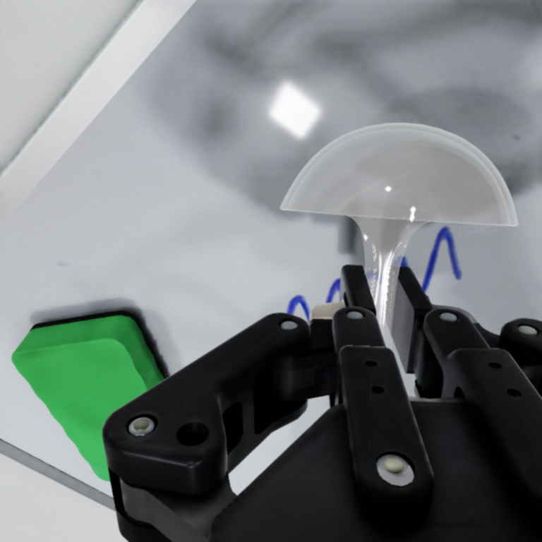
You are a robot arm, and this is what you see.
From the camera's viewpoint, the closer of the surface at <497, 475> and the clear spoon at <423, 169> is the surface at <497, 475>.
Along the camera's viewing axis, the surface at <504, 248> is 19.3 cm out.
From where the picture was taken, the surface at <29, 116> is about 18.2 cm away.
